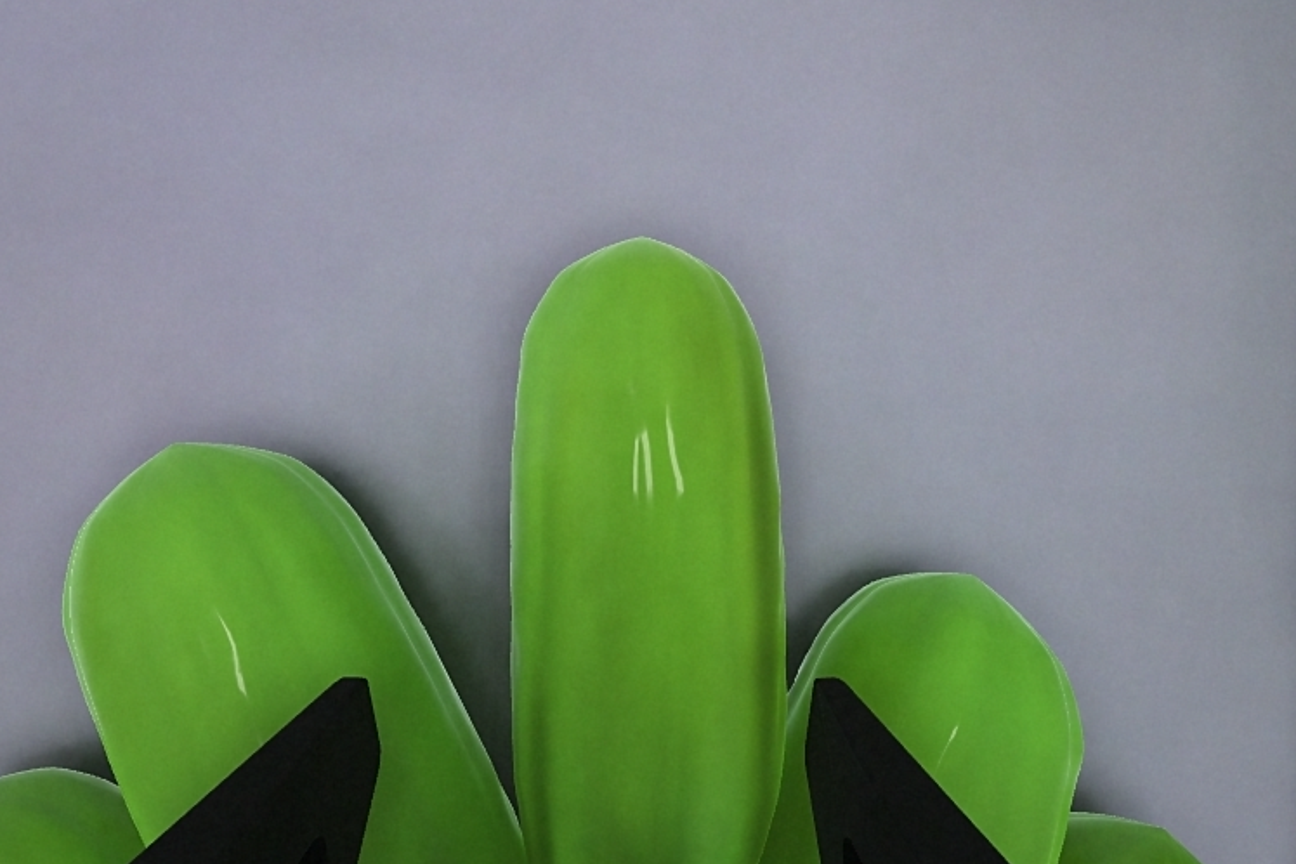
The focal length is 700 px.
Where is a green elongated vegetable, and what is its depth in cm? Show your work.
Pixel: (670, 361)
Edges: (510, 561), (783, 561)
Span in pixels = 783 - 510 = 273 px
Actual span: about 4.5 cm
Depth = focal length * actual span / span in pixels = 700 * 4.5 / 273 = 11.5 cm
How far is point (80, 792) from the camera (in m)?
0.11
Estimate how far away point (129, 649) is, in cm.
9.5
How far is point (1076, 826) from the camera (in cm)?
13.0
